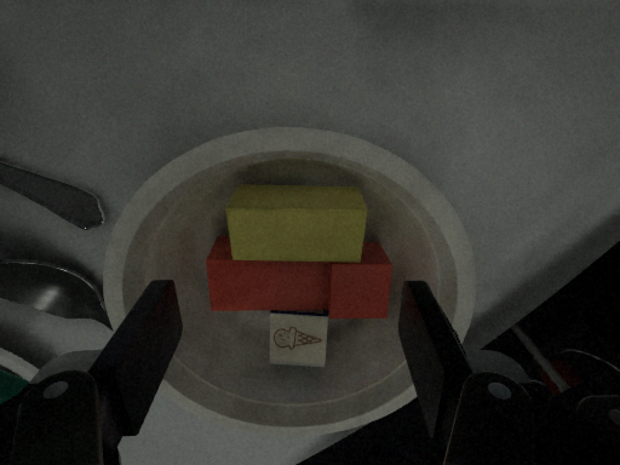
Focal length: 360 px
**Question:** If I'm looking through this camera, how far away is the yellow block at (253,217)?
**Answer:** 15.5 cm

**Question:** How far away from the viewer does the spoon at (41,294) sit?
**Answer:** 21.2 cm

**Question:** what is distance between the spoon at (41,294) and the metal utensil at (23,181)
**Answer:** 6.8 cm

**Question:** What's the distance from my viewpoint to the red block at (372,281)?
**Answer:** 17.2 cm

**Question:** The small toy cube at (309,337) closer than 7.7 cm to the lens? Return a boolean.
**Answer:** false

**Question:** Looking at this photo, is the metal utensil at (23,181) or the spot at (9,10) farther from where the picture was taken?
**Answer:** the metal utensil at (23,181)

